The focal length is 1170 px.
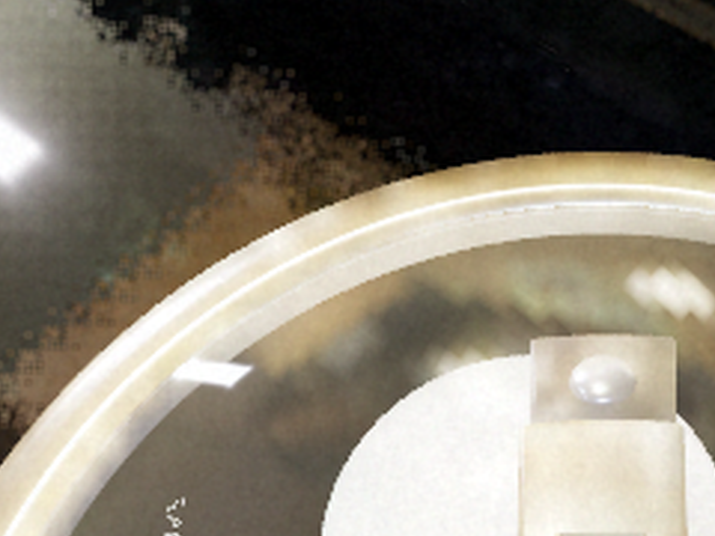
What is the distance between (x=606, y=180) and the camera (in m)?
0.177

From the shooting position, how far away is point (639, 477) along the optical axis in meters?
0.112

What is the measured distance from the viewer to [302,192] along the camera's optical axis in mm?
353

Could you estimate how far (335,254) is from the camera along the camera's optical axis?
17.9 centimetres

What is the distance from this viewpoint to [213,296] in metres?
0.178

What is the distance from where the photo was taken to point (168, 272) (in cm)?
34.4

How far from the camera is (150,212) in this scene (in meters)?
0.357

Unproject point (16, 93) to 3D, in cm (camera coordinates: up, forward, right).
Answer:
(5.3, 39.3, -10.2)

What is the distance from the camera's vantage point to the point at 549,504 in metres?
0.112

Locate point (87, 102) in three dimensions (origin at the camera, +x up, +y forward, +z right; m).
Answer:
(0.050, 0.386, -0.080)

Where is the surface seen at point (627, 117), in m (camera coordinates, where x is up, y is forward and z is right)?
(0.046, 0.348, 0.081)

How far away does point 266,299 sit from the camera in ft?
0.582
